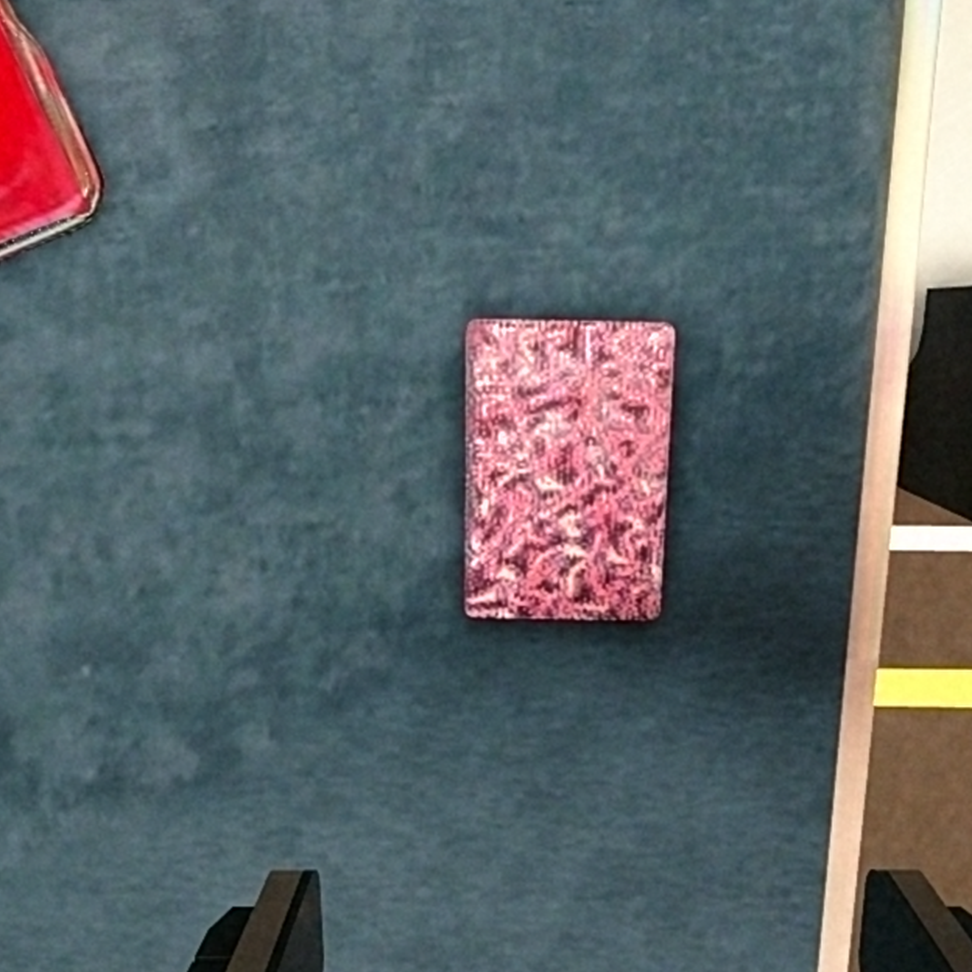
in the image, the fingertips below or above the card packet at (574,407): below
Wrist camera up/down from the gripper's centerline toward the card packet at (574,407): up
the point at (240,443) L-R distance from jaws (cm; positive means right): -9.4
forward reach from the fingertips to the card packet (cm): 12.3
